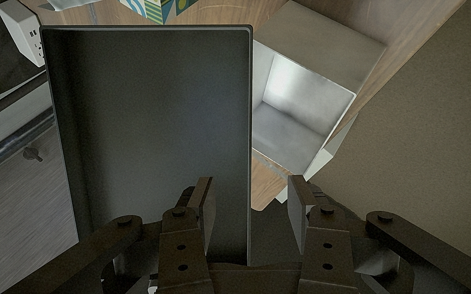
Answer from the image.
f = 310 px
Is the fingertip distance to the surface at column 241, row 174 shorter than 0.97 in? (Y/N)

N.

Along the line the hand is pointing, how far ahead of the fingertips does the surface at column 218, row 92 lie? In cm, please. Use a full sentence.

In the gripper's forward direction, the gap from the tips to the surface at column 218, row 92 measures 5.0 cm.

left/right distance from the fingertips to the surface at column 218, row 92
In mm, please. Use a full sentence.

To line the gripper up with the surface at column 218, row 92, it needs to move 20 mm left.

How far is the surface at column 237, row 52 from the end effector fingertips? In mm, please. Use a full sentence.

The surface at column 237, row 52 lies roughly 87 mm from the fingertips.

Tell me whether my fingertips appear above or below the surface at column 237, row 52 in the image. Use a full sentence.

The fingertips appear below the surface at column 237, row 52 in the image.

